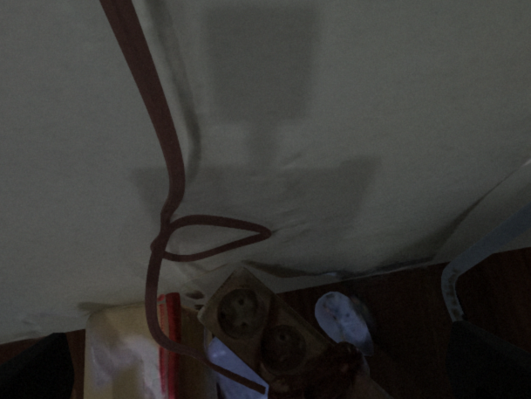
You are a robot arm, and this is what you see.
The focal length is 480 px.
Work out how the tool tip must move in its own frame to touch the reddish-brown cable. -> left 0.032 meters; up 0.074 meters; forward 0.035 meters
Which one's nearer to the gripper jaws — the brown power strip or pixel (x=357, y=333)? -> the brown power strip
How far off is pixel (x=272, y=360) from the hand's fingertips? -> 0.336 meters
Looking down the gripper's axis, how far ahead of the tips is pixel (x=285, y=372)? -> 0.232 meters
